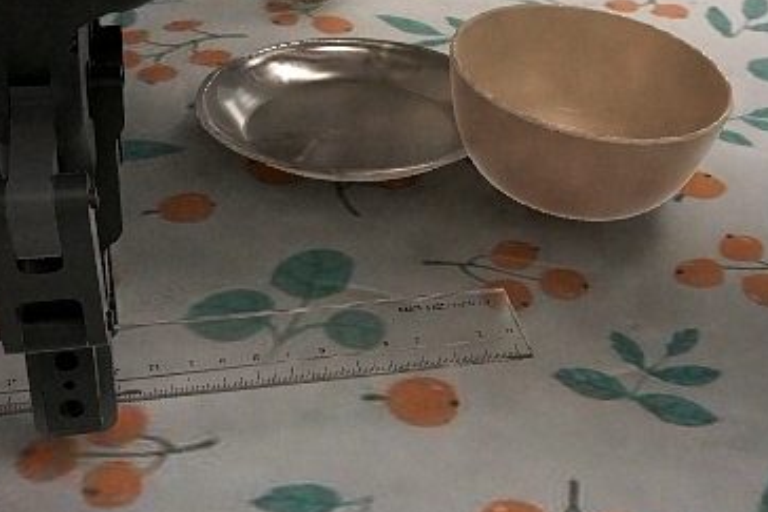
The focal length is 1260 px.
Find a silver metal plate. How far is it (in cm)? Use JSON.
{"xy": [408, 119], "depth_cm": 60.1}
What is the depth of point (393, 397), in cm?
42.2
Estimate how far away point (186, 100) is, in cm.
60.4
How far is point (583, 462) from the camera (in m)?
0.401
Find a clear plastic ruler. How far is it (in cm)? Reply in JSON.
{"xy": [212, 340], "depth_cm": 38.4}
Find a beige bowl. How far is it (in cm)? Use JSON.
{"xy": [604, 93], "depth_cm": 57.9}
